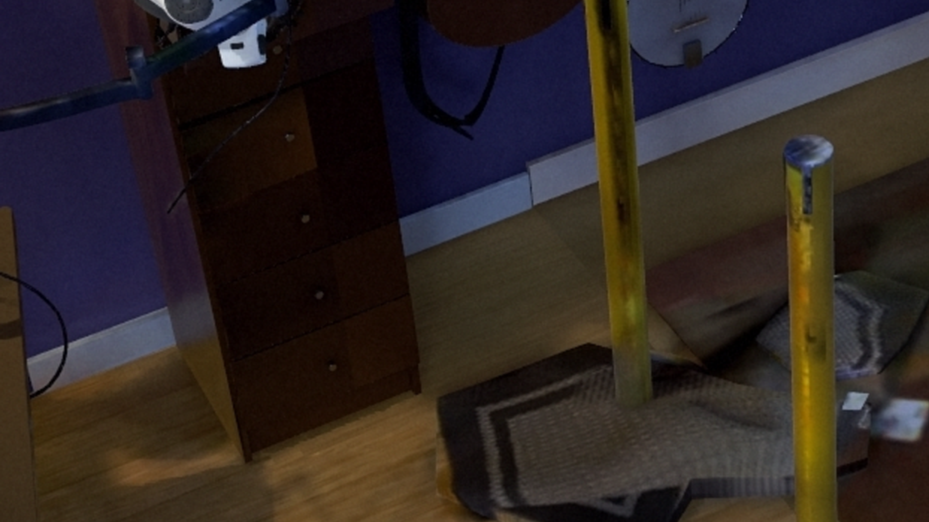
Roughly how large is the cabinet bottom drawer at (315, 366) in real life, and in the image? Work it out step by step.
Real span ≈ 35.7 cm
Endpoints: (236, 396), (415, 329)
Span in pixels = √((415 − 236)² + (396 − 329)²) = 191 px
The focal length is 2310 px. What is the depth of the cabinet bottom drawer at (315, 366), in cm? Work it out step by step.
Depth = focal length × real span / span in pixels = 2310 × 35.7 / 191 = 431.8 cm
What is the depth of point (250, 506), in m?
4.243
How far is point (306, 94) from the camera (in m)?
3.883
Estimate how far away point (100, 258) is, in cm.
441.0
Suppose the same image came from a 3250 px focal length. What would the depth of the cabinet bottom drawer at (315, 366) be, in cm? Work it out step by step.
Depth = focal length × real span / span in pixels = 3250 × 35.7 / 191 = 607.5 cm
